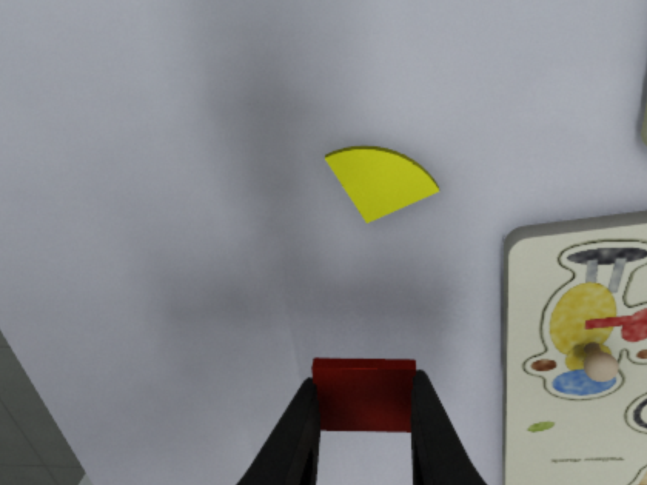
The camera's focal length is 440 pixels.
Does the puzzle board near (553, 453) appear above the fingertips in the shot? no
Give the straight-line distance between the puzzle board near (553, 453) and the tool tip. 4.6 inches
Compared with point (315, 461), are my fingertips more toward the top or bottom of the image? top
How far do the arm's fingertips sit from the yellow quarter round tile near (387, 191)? 2.1 inches
